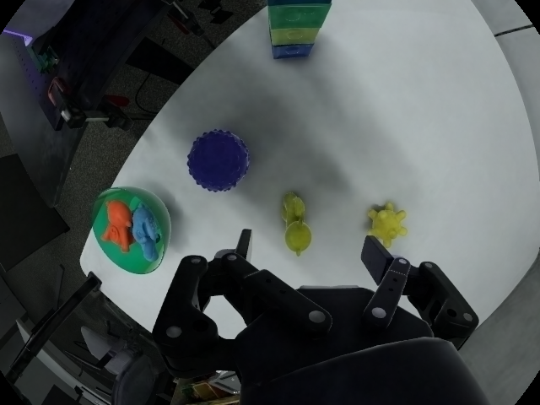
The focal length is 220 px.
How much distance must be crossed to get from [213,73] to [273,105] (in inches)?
4.27

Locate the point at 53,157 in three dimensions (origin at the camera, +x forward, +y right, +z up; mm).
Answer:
(226, -352, 73)

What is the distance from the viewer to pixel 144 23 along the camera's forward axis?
0.568ft

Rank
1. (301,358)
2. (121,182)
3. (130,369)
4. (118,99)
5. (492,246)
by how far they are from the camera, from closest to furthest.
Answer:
(301,358)
(118,99)
(121,182)
(492,246)
(130,369)

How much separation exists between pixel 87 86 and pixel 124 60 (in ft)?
0.223

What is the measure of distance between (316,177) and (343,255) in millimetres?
157

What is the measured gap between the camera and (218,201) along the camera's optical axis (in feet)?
1.163

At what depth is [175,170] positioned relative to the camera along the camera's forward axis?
339 mm

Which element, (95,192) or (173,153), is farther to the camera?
(95,192)

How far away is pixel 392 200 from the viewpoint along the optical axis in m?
0.346

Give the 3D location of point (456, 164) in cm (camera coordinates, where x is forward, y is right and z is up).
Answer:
(31.9, 37.1, 7.4)

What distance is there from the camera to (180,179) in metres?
0.344

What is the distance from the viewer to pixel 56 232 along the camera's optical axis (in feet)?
3.245

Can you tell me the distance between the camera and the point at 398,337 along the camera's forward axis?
0.062 m

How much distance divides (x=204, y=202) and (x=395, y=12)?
0.487 meters

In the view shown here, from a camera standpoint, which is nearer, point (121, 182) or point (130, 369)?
point (121, 182)

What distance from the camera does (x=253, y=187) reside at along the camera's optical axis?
0.346 meters

